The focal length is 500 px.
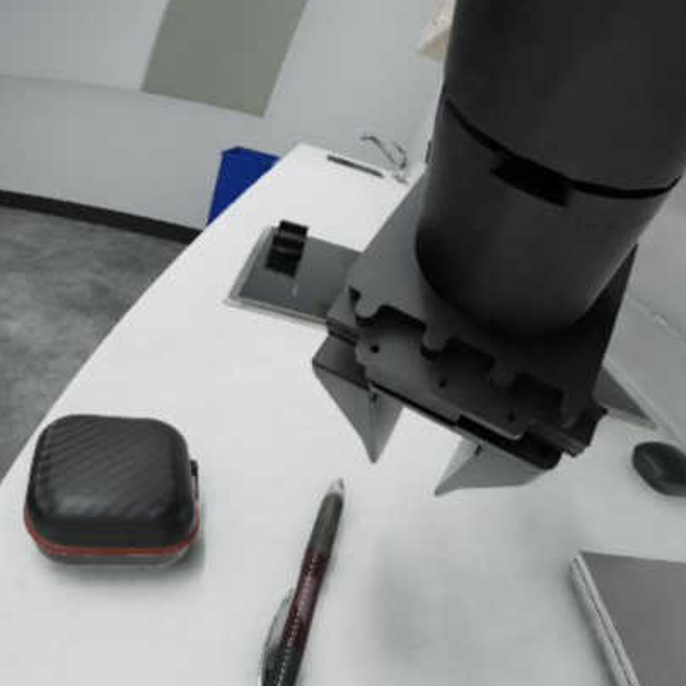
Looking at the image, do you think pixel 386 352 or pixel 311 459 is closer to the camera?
pixel 386 352

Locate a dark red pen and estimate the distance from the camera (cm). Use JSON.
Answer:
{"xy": [273, 685], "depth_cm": 14.2}

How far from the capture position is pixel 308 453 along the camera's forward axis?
28.2 centimetres

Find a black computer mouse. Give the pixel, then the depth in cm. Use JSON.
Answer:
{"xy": [666, 480], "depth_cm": 35.8}

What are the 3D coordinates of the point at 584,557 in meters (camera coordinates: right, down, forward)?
(0.132, 0.115, 0.234)

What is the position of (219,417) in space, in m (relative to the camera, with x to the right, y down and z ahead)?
(-0.073, 0.042, 0.287)

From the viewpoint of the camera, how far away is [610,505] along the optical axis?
1.073 ft

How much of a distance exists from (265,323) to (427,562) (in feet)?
0.82

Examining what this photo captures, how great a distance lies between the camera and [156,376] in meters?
0.30

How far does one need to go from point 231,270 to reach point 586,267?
1.459 ft

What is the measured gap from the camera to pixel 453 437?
34.7cm

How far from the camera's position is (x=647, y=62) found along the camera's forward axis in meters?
0.06

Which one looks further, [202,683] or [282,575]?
[282,575]

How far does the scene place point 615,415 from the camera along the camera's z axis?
0.49 metres

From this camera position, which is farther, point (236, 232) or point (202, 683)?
point (236, 232)

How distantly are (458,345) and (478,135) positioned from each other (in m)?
0.06

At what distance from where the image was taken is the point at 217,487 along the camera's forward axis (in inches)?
9.28

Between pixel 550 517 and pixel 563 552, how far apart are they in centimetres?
3.1

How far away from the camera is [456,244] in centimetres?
11.4
